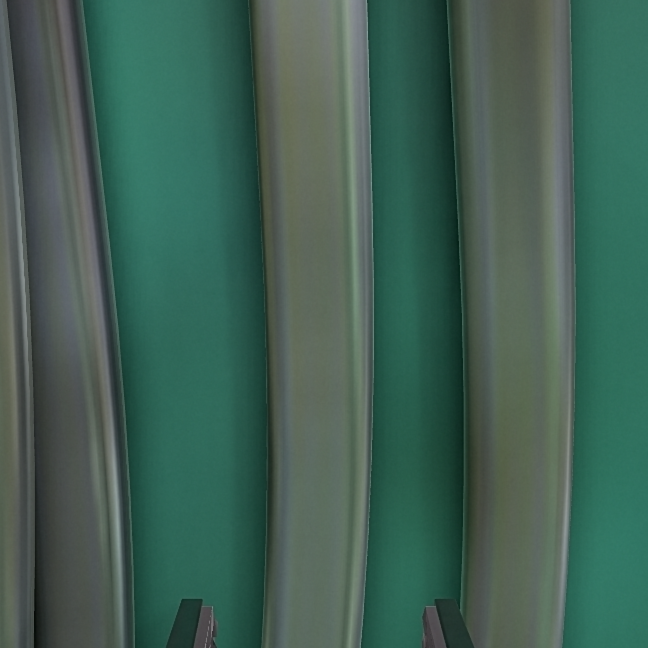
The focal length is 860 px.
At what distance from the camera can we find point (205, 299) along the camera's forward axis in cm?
23.1

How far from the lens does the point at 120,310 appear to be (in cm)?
23.2

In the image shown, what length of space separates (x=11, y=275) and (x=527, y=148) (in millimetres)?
125

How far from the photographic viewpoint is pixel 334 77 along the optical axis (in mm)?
201

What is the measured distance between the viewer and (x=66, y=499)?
0.227 meters

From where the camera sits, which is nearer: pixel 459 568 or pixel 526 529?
pixel 526 529

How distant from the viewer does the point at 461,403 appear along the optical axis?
23.9 cm

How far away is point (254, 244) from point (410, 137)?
0.161ft

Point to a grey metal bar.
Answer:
(329,298)

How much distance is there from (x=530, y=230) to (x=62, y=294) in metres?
0.117

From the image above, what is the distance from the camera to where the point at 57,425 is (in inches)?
8.75

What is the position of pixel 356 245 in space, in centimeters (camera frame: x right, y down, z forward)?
(0.8, -1.9, 21.1)

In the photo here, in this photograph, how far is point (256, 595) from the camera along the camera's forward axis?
25.4 cm

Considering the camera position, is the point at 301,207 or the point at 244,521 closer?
the point at 301,207

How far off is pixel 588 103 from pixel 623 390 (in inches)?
3.08

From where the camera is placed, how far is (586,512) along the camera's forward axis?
0.248 metres

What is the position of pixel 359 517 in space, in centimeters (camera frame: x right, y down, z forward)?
(0.9, 5.1, 23.0)
